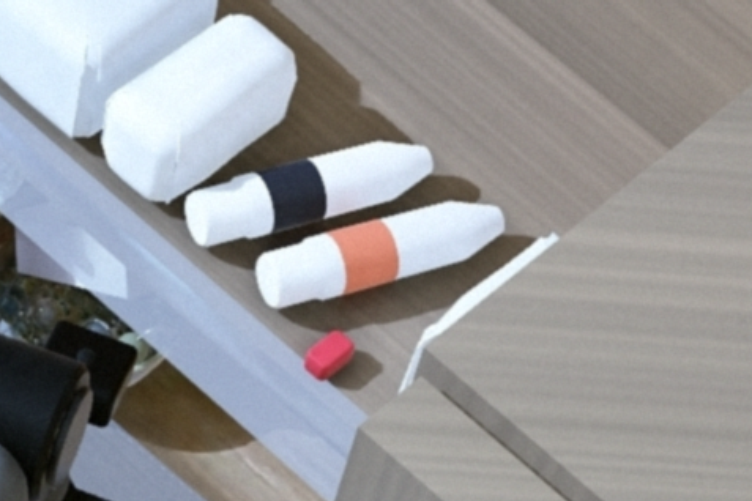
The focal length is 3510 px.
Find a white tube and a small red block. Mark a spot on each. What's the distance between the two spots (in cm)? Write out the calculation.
White tube: pixel (366, 248), depth ~ 146.7 cm
Small red block: pixel (317, 358), depth ~ 145.0 cm
Offset in the image plane ~ 5.1 cm
Depth offset = 146.7 - 145.0 = 1.7 cm
Distance = sqrt(offset in the image plane**2 + depth offset**2) = sqrt(5.1**2 + 1.7**2) = 5.4 cm
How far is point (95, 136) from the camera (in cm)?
151.1
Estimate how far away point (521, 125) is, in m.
1.55
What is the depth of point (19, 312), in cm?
184.6
